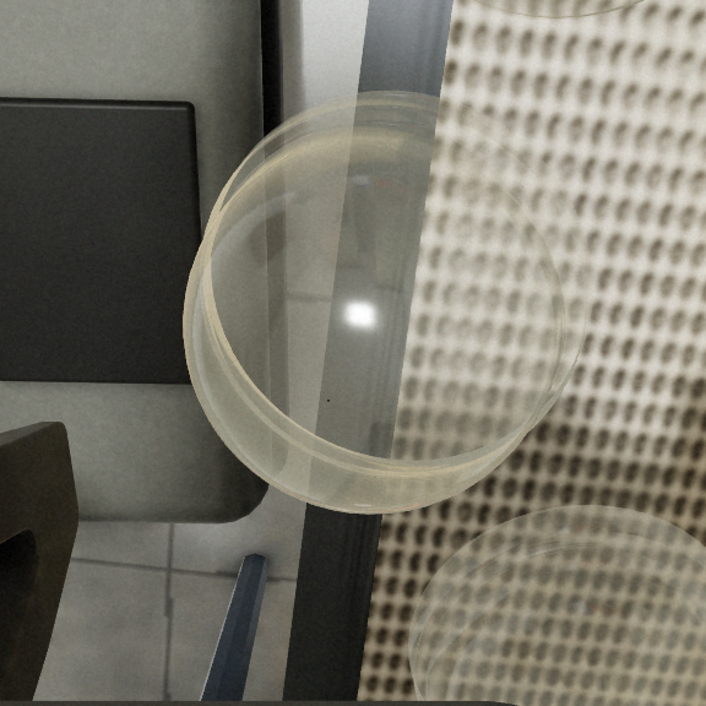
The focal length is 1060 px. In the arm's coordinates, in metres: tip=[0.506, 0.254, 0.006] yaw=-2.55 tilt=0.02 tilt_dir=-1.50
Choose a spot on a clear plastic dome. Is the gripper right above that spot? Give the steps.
Clear plastic dome: pixel (337, 243)
Where the gripper would land: (397, 393)
Error right in the image ≈ -0.008 m
Error up in the image ≈ 0.019 m
Image right, in the arm's axes = (cos(yaw), sin(yaw)) = (cos(-2.55), sin(-2.55)) = (-0.830, -0.558)
Image up, in the arm's axes = (-sin(yaw), cos(yaw)) = (0.558, -0.830)
Move = error right × image right + error up × image up = -0.008 × (-0.830, -0.558) + 0.019 × (0.558, -0.830) = (0.017, -0.011) m
Goal = tip + move = (0.506, 0.254) + (0.017, -0.011) = (0.523, 0.243) m
Length of the move = √(0.017² + (-0.011)²) = 0.02025 m
Lined up (within 0.02 m)? 0.02025 ≥ 0.02, so no
